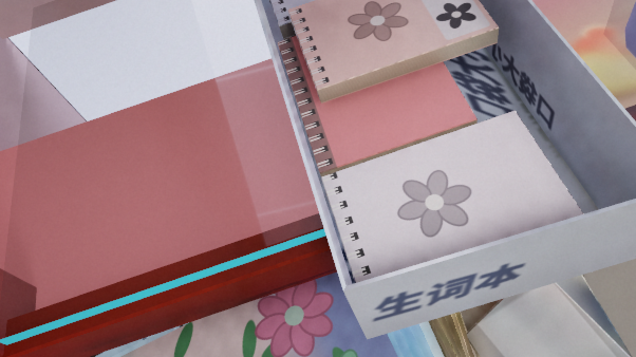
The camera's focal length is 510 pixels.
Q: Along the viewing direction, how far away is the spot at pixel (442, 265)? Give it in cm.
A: ~17.9cm
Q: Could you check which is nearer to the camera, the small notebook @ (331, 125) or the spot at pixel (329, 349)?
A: the small notebook @ (331, 125)
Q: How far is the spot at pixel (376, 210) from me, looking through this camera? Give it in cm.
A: ~22.5cm
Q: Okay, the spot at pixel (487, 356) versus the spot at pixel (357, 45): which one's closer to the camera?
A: the spot at pixel (357, 45)
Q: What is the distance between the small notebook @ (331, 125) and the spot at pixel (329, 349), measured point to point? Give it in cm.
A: ~13.7cm
